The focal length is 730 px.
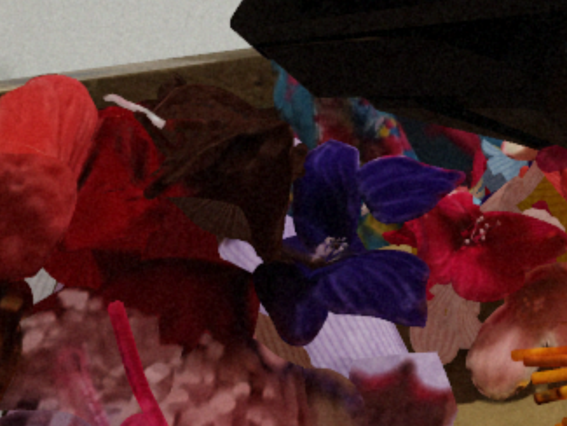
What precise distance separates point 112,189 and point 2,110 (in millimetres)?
64

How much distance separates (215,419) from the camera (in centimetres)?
32.7

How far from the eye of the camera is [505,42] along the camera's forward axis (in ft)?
0.451

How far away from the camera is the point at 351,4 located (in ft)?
0.489

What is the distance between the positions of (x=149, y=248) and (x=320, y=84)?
0.214m

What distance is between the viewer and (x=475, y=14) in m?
0.126

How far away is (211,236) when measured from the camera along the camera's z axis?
1.347ft

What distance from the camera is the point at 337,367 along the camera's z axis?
408 mm

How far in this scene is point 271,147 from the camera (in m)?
0.298

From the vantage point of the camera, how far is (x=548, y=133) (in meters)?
0.170

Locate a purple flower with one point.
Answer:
[330, 198]

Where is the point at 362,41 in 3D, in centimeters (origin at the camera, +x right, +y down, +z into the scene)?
(1.7, -3.8, 15.9)

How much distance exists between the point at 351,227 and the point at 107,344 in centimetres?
12.1

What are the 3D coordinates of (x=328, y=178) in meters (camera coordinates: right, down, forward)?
(0.023, -0.018, 0.368)

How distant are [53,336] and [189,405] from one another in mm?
61
